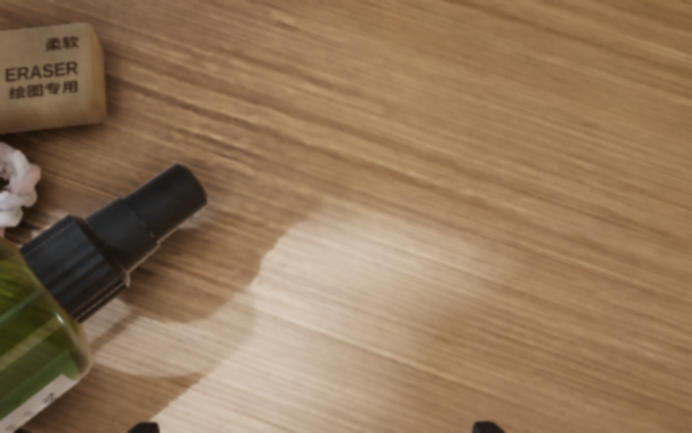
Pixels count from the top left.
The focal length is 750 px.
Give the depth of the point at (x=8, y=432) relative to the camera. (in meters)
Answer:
0.163
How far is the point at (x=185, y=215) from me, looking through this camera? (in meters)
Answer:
0.178
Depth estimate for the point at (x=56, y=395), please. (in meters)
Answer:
0.166
